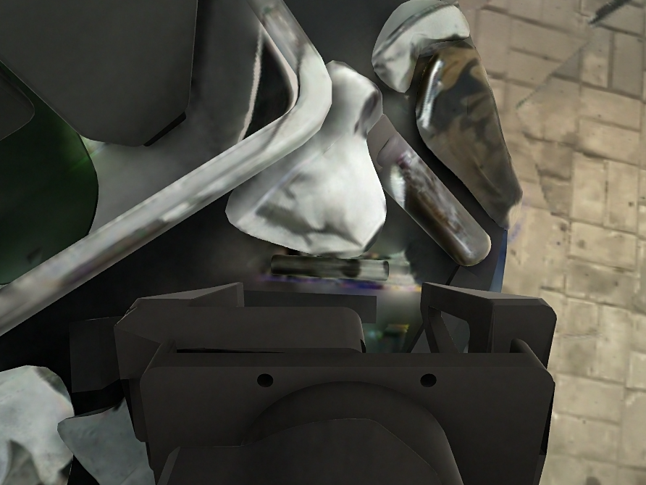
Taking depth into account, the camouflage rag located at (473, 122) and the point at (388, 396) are 235 mm apart.
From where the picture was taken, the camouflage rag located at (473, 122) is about 296 mm away.
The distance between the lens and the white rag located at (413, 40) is 290 mm.
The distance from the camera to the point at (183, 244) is 287 mm.
